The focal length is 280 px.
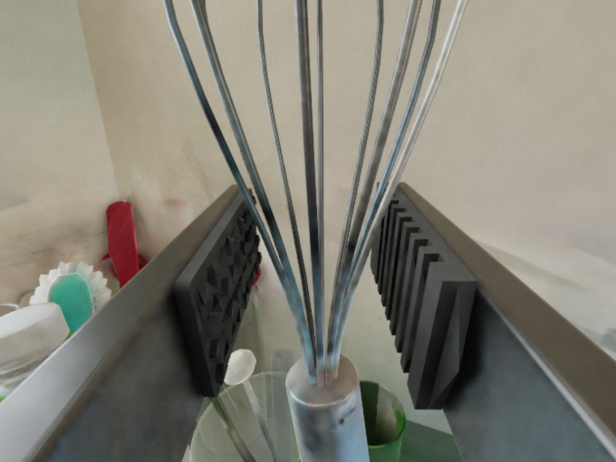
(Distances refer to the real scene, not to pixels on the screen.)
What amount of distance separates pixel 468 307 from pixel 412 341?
1.5 centimetres

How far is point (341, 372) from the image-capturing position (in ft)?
0.221

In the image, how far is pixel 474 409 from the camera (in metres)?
0.035

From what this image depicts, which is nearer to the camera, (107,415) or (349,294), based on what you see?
(107,415)

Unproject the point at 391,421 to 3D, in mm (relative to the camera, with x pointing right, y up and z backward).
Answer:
(87, -194, -301)

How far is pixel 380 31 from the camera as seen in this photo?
67 millimetres

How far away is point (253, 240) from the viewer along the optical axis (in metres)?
0.069

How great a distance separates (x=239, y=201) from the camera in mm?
60

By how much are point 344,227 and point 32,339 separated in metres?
0.151

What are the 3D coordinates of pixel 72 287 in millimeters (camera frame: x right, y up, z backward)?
(-183, -43, -219)

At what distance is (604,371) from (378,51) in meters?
0.073

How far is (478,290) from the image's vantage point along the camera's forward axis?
33mm

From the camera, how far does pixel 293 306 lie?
62mm

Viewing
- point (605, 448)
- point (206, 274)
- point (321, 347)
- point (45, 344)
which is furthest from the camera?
point (45, 344)

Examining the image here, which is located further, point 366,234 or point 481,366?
point 366,234

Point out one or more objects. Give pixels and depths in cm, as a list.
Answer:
- metal whisk [323,430]: 6.1 cm
- red spatula [124,234]: 44.8 cm
- white scoop [247,360]: 20.8 cm

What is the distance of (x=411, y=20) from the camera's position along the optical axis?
33mm
